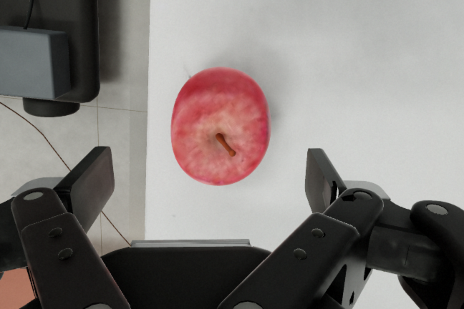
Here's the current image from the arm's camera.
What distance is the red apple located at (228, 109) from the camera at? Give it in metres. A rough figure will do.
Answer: The depth is 0.19 m.
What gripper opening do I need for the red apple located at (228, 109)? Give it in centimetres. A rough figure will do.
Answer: Approximately 6 cm.
